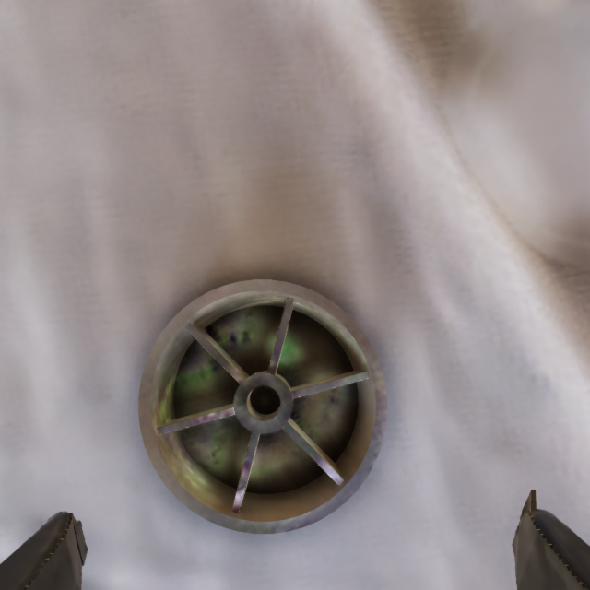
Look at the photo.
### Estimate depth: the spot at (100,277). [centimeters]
around 13.6 centimeters

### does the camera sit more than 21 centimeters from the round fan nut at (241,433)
no

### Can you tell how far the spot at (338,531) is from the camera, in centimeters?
around 13.1 centimeters

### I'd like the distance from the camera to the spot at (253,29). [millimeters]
around 143 millimeters

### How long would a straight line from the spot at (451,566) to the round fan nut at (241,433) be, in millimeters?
around 59 millimeters

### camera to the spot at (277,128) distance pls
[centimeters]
around 14.1 centimeters

